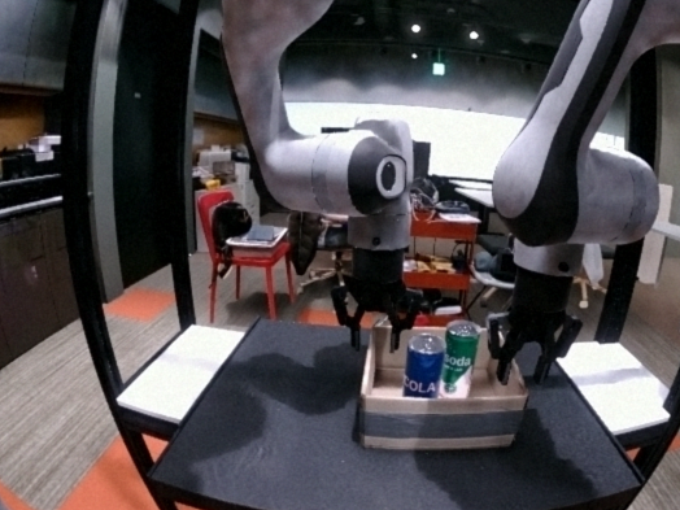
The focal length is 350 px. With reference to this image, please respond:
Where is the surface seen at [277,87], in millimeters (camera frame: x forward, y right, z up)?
(367, -76, 189)

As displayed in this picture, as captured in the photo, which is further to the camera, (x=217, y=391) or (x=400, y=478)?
(x=217, y=391)

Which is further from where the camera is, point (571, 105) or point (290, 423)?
point (290, 423)

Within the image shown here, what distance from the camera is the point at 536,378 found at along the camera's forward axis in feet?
1.377

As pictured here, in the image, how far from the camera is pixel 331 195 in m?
0.366

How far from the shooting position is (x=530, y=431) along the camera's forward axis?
42.8 centimetres

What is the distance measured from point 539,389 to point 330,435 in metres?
0.370

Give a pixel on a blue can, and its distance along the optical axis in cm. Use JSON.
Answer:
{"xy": [418, 384], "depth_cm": 43.9}

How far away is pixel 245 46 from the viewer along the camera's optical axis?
0.276 m

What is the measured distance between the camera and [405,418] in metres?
0.406

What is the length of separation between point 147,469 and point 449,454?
0.560m

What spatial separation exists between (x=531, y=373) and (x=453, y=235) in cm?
124.7

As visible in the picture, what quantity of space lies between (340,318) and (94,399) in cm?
157.0

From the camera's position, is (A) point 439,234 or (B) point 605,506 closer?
(B) point 605,506

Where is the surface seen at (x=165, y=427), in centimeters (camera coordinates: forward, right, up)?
(48.7, -29.2, -28.3)

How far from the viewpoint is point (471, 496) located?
0.335 m

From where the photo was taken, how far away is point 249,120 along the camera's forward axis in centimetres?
36.3

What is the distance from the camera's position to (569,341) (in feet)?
1.274
